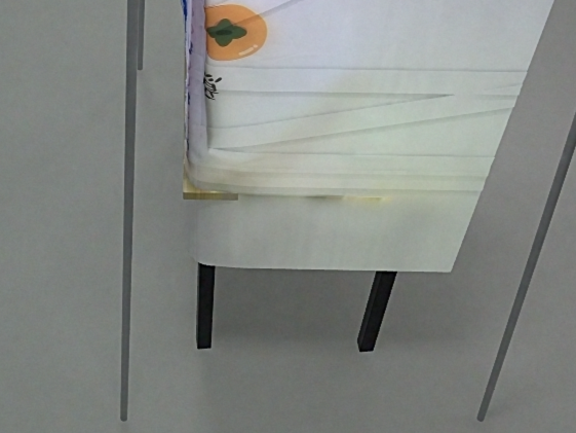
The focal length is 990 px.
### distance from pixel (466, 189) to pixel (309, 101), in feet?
1.5 feet

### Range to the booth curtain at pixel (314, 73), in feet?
6.2 feet

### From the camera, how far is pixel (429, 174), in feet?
7.0 feet

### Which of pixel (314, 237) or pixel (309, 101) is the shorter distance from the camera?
pixel (309, 101)

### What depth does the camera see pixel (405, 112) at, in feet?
6.5 feet

